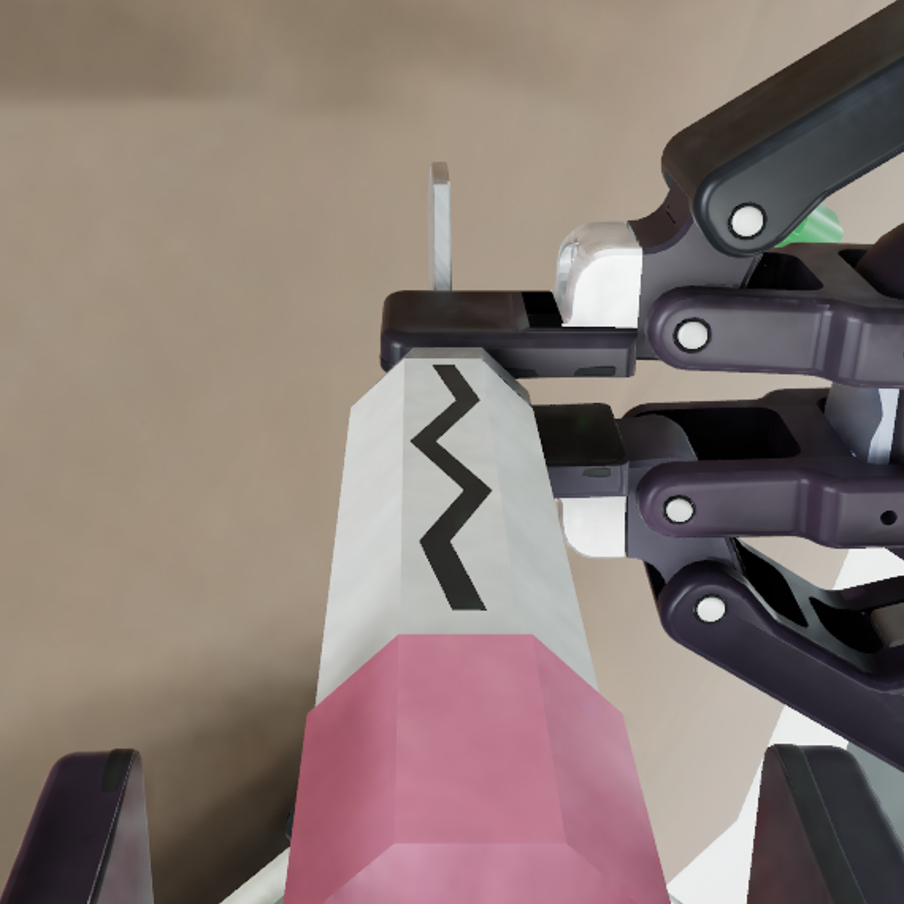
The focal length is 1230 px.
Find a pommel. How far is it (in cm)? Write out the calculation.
Pixel: (444, 873)
Edges: (284, 900), (670, 900)
Apparent size = 670 − 284 = 386 px
True size ≈ 2.8 cm
Distance from the camera = focal length × true size / apparent size = 1230 × 2.8 / 386 = 8.9 cm
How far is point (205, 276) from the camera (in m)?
0.328
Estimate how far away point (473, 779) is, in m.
0.089
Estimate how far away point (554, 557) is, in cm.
13.3
